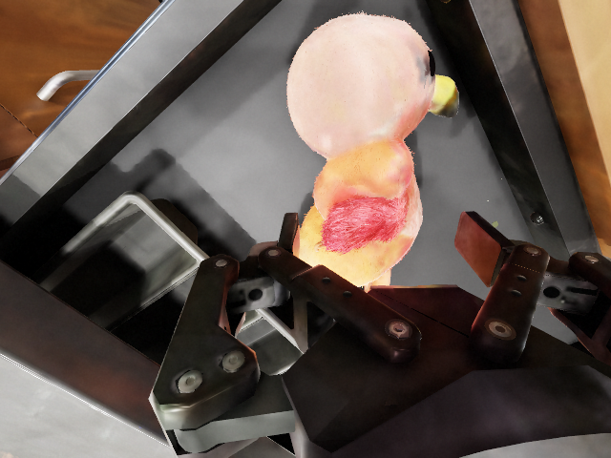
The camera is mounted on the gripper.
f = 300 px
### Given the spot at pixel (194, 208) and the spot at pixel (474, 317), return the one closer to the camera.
spot at pixel (474, 317)

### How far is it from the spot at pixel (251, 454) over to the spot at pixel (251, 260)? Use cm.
20.5

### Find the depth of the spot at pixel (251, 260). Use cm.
12.1

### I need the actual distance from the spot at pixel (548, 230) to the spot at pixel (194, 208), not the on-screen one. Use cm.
27.1

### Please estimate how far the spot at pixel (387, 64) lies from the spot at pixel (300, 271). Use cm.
10.8

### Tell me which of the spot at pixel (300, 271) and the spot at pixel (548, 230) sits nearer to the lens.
spot at pixel (300, 271)

